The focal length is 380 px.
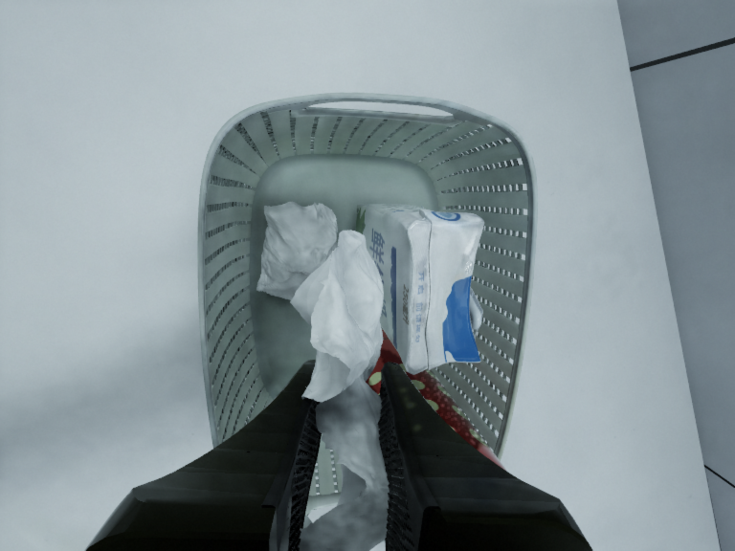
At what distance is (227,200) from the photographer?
0.19 m

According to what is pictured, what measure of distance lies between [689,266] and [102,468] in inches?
18.27

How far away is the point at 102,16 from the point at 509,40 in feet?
0.78

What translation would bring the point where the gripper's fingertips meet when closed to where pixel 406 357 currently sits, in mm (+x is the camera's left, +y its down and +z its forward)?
(-22, 1, 50)

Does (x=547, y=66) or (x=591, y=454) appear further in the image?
(x=591, y=454)

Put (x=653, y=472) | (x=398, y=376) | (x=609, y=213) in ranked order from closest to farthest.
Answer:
(x=398, y=376)
(x=609, y=213)
(x=653, y=472)

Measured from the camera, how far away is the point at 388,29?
9.17 inches

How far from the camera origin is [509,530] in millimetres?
50

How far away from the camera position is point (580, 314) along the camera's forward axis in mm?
317

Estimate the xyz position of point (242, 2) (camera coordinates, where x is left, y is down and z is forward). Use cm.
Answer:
(7.0, -15.3, 21.4)

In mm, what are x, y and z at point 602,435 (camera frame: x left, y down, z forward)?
(-220, 150, 357)

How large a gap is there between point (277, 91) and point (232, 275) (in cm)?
11.3

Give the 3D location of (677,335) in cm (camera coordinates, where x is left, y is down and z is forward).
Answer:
(-28.0, 5.4, 34.5)

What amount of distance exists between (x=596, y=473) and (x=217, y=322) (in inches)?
15.10

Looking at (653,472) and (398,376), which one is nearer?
(398,376)

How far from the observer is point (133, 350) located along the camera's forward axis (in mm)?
250

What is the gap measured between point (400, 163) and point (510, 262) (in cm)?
9.9

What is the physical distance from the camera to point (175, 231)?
0.24 metres

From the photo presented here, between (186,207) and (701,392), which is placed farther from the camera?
(701,392)

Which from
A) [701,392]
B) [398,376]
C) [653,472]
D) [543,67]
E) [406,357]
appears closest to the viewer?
[398,376]

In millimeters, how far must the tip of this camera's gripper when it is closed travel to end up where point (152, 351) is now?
190

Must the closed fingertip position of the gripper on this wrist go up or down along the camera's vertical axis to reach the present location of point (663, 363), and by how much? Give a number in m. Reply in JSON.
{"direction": "down", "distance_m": 0.044}

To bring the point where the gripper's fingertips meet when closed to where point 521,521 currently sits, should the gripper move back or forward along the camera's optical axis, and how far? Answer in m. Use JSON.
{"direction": "back", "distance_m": 0.072}

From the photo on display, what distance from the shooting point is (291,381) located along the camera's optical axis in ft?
0.33

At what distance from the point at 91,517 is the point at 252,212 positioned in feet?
0.82

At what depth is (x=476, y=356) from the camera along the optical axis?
174 millimetres

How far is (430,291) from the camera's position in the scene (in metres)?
0.16
